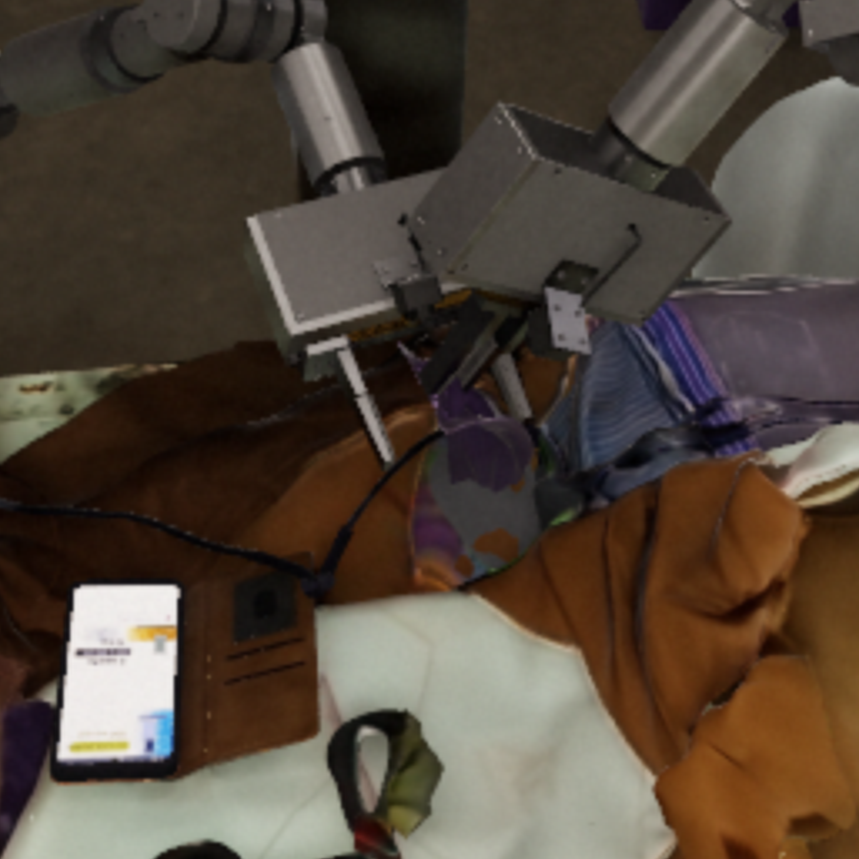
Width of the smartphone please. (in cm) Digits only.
16.8
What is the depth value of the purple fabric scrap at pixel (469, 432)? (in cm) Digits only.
105.0
